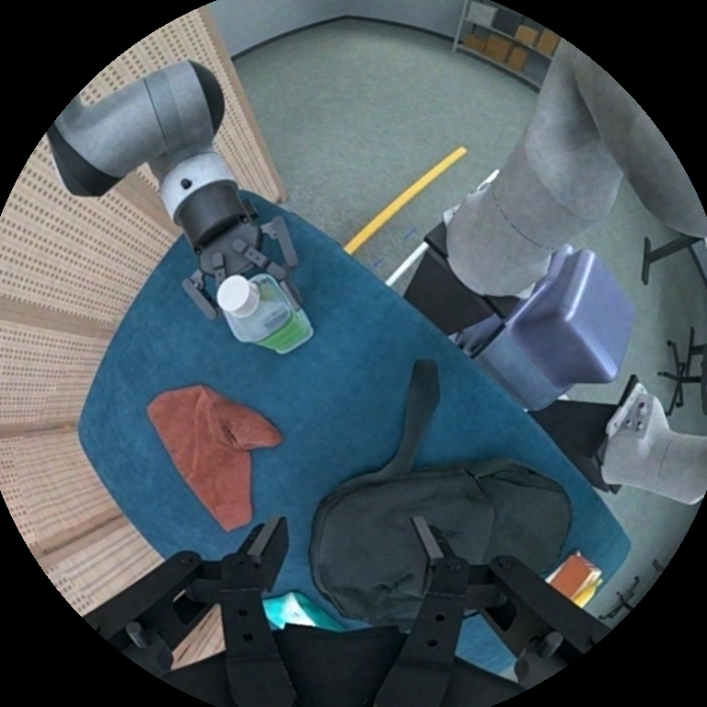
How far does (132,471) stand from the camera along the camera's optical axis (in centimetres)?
34.6

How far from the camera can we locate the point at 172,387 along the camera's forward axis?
35.6 cm

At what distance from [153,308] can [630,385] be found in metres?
0.949

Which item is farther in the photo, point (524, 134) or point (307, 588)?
point (307, 588)

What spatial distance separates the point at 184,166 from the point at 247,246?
0.122 meters

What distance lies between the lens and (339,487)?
32.2cm

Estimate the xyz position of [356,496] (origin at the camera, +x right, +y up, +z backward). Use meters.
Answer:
(0.004, -0.185, -0.302)

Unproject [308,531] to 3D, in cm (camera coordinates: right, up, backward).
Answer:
(-6.8, -27.2, -33.1)

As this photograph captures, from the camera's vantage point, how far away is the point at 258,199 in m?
0.379

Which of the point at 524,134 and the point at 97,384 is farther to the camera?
the point at 97,384

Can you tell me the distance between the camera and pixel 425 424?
332 mm

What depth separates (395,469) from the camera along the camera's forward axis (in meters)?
0.313

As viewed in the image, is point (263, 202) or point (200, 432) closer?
point (200, 432)

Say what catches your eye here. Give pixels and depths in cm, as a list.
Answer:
- plastic bottle (260, 327): 22.5 cm
- reddish-brown cloth (179, 418): 34.7 cm

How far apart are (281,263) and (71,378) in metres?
0.971

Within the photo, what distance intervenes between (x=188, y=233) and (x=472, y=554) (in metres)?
0.540

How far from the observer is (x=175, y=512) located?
1.108 ft

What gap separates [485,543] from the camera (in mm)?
262
